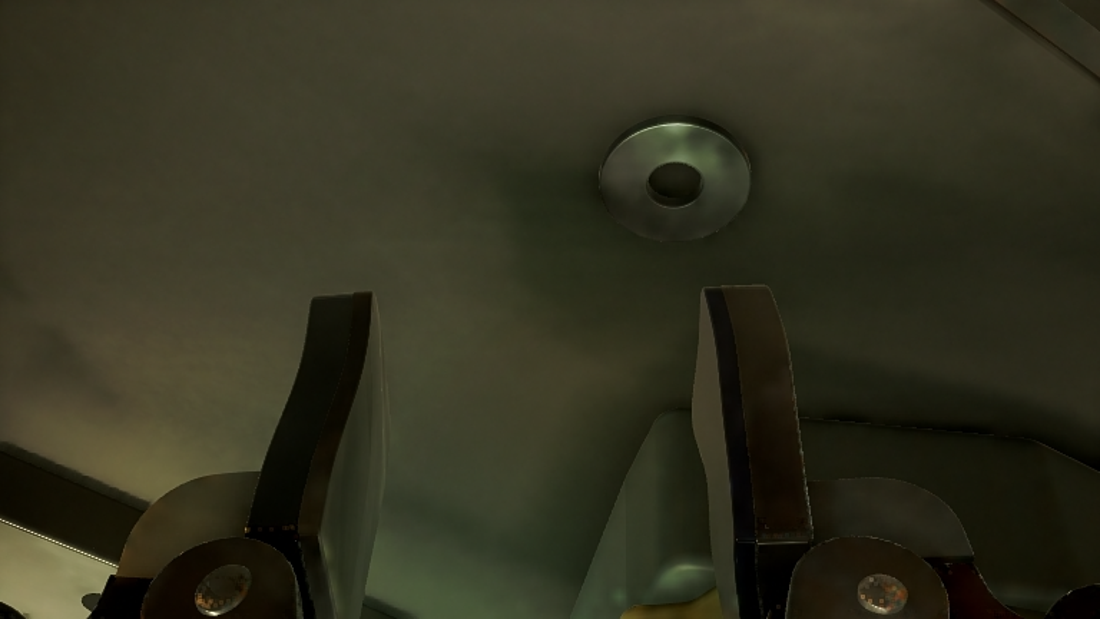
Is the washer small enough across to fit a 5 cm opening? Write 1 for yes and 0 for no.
1
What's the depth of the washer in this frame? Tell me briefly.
Roughly 16.2 cm from the viewpoint.
